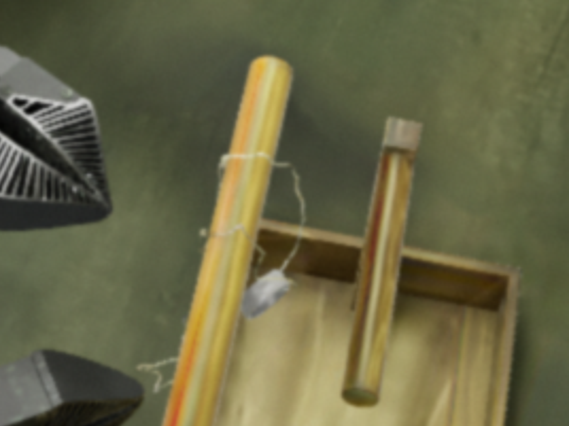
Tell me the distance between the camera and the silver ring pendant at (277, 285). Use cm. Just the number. 66.5
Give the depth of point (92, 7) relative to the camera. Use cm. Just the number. 102.5
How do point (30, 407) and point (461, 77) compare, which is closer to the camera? point (30, 407)
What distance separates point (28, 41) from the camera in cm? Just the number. 100.6
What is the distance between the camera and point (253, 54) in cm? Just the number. 101.3
